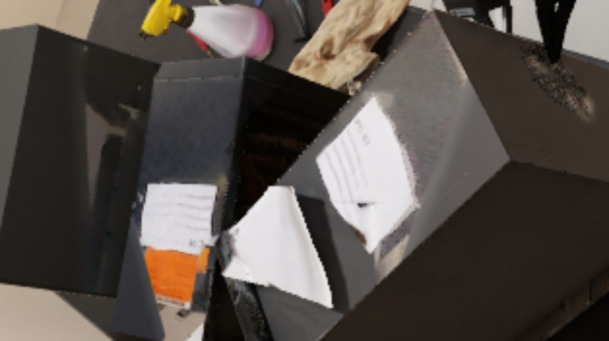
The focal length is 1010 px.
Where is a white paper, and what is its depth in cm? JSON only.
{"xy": [272, 229], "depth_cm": 102.0}
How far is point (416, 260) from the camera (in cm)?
94.7
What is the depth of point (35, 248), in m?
1.351
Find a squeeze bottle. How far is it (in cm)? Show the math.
Position in the image: (253, 41)
Endpoints: (188, 28), (275, 33)
Size in the image = √((275 - 188)² + (33 - 28)²) = 87 px
Physical size ≈ 14.0 cm
Depth = focal length × physical size / size in the image = 1010 × 14.0 / 87 = 162.5 cm
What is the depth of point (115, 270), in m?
1.437
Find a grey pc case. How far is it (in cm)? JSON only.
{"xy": [509, 194], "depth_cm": 90.4}
